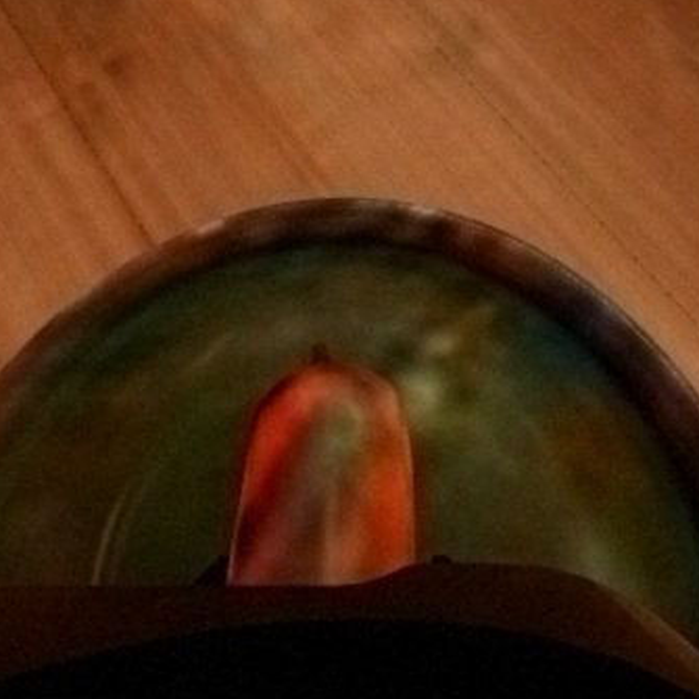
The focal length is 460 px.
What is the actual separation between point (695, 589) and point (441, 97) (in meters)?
0.190

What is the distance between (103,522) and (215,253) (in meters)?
0.087

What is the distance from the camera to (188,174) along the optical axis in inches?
7.27

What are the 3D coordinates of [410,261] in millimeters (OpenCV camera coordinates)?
(19, -28, 138)

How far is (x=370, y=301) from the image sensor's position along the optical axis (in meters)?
0.149

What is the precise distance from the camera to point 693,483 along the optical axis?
0.400ft

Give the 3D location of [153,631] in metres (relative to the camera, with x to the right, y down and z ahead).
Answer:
(-0.006, 0.008, 0.015)

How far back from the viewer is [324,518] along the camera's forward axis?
9.8 cm

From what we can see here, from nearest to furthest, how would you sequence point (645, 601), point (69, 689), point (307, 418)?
point (69, 689), point (307, 418), point (645, 601)

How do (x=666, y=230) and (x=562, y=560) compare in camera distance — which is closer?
(x=562, y=560)

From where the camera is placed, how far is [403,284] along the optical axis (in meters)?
0.144

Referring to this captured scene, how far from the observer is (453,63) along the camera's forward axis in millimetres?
193

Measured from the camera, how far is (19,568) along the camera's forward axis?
137mm

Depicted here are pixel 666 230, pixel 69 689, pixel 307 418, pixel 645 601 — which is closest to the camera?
pixel 69 689

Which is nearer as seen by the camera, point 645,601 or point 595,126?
point 645,601

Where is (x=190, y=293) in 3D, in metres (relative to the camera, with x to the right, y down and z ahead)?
(-0.047, -0.018, 0.138)

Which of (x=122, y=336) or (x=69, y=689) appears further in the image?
(x=122, y=336)

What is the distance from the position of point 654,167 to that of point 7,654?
0.774ft

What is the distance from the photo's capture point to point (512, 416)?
14.9 centimetres

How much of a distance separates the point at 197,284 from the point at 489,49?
172 mm

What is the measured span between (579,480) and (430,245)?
0.272 feet

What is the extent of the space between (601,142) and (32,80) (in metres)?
0.252

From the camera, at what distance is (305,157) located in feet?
0.609
